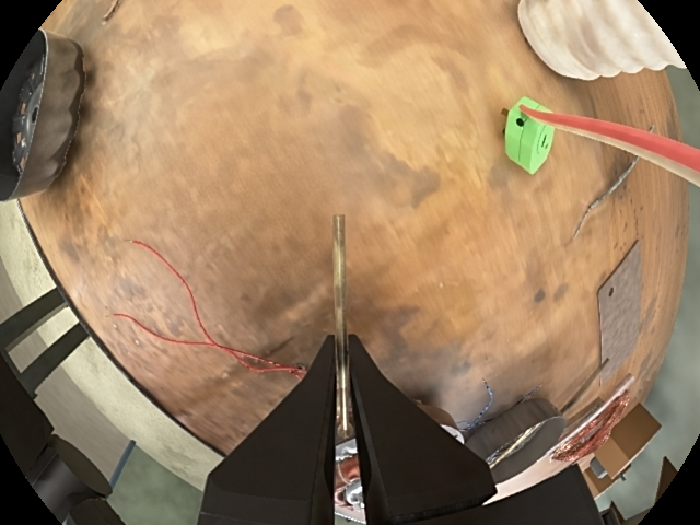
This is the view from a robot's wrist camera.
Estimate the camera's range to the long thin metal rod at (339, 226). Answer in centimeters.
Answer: That's 8.3cm.
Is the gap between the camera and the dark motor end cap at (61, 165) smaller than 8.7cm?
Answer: no
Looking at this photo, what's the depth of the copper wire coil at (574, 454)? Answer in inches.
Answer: Looks like 12.3in.
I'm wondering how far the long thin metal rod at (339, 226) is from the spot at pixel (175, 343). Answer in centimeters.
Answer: It's about 18.7cm.
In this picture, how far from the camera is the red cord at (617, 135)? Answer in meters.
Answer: Depth: 0.034m.
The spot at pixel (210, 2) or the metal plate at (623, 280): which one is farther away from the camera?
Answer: The metal plate at (623, 280) is further.
